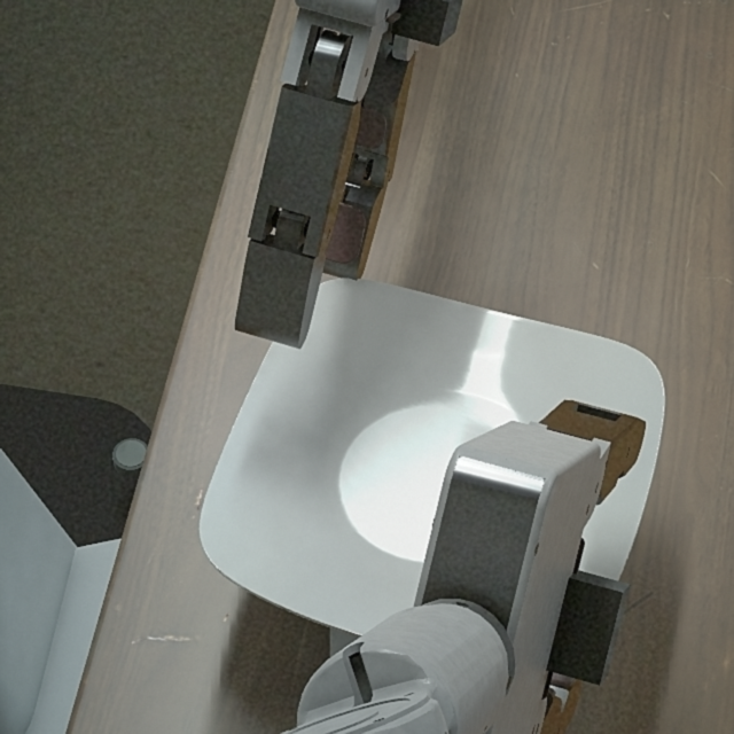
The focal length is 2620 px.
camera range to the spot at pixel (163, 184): 9 ft.
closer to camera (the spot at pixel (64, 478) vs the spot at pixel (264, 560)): The spot at pixel (264, 560).
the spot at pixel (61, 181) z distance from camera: 9 ft.
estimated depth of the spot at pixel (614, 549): 4 ft.
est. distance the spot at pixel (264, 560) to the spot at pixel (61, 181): 5 ft.
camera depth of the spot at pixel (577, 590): 4 ft.
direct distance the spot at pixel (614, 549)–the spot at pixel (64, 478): 3 ft.
